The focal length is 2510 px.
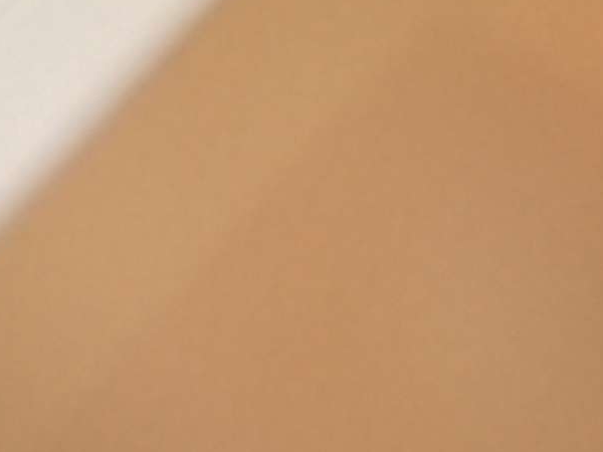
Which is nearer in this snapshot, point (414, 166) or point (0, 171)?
point (414, 166)

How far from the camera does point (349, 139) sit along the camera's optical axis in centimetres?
44.7

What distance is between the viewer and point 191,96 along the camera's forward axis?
47.5 cm

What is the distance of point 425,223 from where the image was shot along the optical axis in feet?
1.40

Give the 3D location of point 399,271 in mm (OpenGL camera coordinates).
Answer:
(17, -8, -424)

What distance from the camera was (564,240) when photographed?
40.9cm

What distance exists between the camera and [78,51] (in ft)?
1.64

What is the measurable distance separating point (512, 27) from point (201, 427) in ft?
0.29

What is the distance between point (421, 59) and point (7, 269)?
9.0 cm

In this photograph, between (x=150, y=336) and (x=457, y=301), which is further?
(x=150, y=336)

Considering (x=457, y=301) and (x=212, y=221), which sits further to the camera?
(x=212, y=221)

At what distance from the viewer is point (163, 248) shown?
45.6 centimetres

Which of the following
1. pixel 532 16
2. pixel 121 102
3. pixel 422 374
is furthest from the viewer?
pixel 121 102

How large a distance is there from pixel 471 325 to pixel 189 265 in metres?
0.06

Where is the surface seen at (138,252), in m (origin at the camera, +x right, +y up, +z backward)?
(-0.030, -0.005, -0.459)

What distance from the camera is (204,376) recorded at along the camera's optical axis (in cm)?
43.4

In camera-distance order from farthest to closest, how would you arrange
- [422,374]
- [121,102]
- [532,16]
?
[121,102] > [532,16] > [422,374]

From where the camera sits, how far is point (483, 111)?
17.08 inches

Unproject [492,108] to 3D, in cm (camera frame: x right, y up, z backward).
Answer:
(3.3, 2.0, -43.3)

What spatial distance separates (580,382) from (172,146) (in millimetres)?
110

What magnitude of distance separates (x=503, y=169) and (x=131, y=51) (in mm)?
98

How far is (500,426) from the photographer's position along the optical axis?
39.5 centimetres

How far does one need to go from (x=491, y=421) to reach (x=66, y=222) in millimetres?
111
